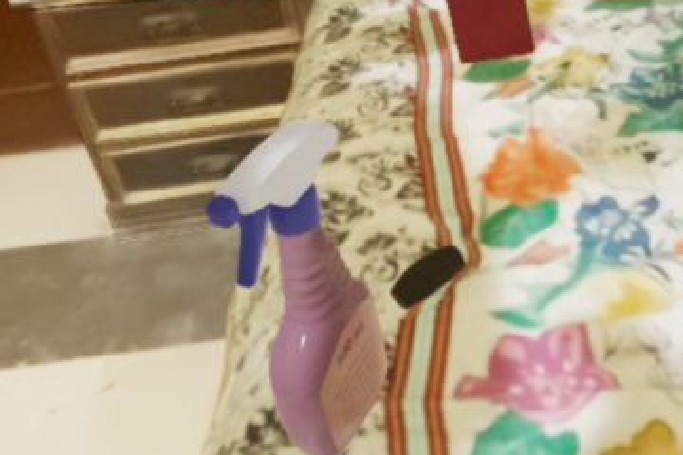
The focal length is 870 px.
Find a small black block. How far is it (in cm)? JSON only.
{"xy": [425, 277], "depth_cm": 71.7}
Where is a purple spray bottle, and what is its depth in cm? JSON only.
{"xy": [332, 378], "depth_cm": 57.1}
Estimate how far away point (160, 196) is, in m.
1.508
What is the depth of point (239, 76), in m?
1.391
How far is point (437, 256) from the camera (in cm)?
73.1
